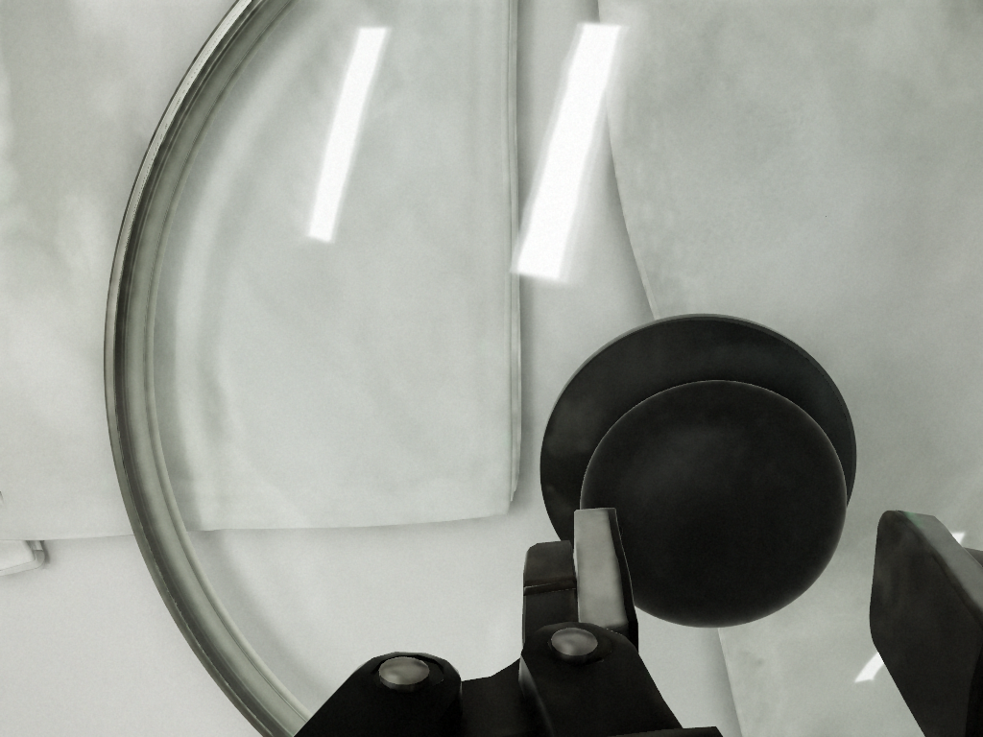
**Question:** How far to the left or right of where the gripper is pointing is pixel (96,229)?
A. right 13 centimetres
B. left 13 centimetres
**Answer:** B. left 13 centimetres

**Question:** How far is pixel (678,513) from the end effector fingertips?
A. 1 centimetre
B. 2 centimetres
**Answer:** B. 2 centimetres

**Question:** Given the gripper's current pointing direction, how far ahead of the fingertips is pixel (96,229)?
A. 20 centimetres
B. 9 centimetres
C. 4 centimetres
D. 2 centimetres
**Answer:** B. 9 centimetres

